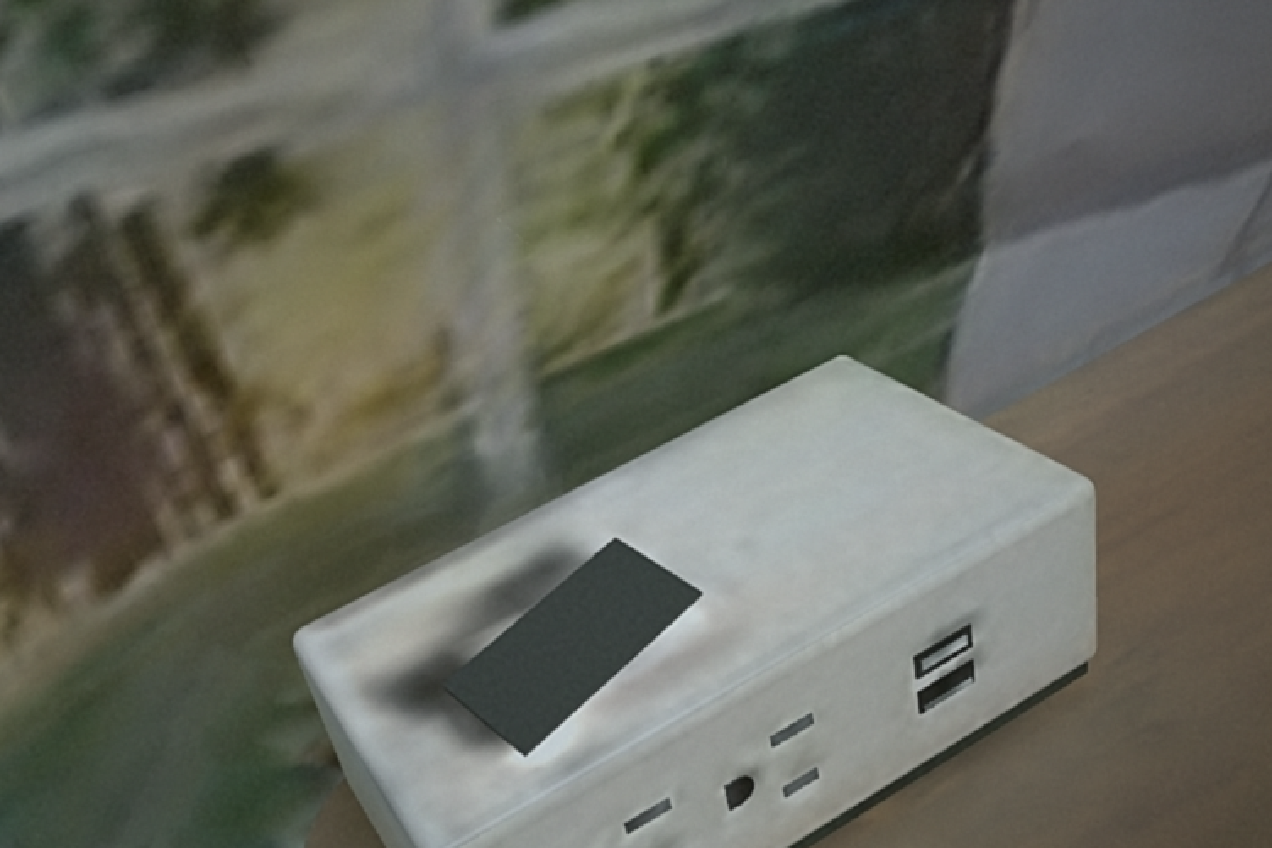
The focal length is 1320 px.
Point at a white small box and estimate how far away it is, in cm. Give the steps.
Location: (621, 733)
Endpoints: (376, 830), (1080, 474)
Apparent size = √((1080 - 376)² + (830 - 474)²) = 789 px
Real size ≈ 14.0 cm
Distance from the camera = focal length × real size / apparent size = 1320 × 14.0 / 789 = 23.4 cm
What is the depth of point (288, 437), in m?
0.260
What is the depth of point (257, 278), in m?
0.239
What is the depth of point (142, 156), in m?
0.218
